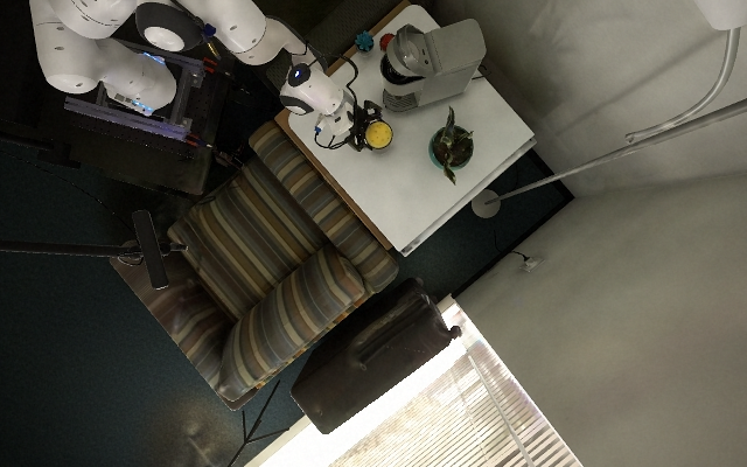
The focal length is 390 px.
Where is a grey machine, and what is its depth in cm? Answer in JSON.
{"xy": [451, 68], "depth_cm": 101.1}
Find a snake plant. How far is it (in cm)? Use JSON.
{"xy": [444, 144], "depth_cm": 121.5}
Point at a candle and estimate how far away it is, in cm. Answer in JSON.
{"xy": [374, 134], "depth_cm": 122.2}
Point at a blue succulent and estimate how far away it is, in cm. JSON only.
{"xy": [368, 48], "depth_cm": 124.4}
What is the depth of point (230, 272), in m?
1.598
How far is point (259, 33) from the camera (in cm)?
83.6
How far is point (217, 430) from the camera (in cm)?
207.5
